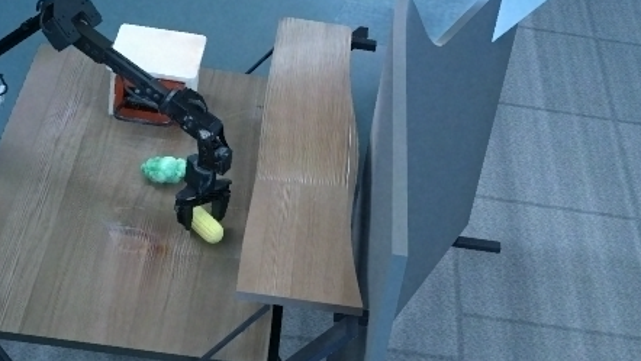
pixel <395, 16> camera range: 8ft.
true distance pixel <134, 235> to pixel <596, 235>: 6ft.
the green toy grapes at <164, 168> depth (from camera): 8ft.
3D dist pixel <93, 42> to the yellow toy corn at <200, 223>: 1ft.
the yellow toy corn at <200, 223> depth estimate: 7ft.
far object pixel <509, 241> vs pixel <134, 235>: Pixel <509, 241>.
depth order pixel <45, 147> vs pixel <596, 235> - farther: Pixel <596, 235>.
